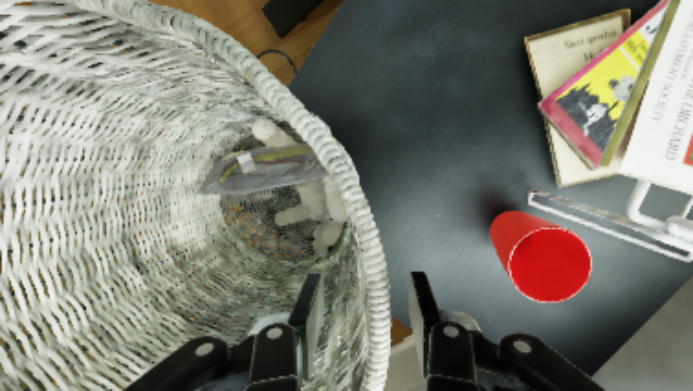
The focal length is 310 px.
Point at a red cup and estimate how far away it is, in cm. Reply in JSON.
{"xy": [539, 268], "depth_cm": 34.6}
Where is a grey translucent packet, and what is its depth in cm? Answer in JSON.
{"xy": [272, 167], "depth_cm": 32.4}
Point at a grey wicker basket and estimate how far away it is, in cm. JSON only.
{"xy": [65, 65], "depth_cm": 15.8}
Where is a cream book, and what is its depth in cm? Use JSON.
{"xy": [583, 43], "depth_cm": 34.3}
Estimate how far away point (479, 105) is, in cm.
37.7
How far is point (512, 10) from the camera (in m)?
0.361
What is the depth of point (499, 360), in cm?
8.8
